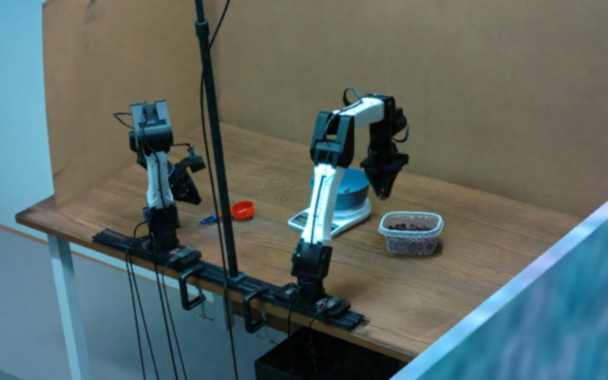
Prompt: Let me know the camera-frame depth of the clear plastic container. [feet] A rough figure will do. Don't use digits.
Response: Thirteen feet

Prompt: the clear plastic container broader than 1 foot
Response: No

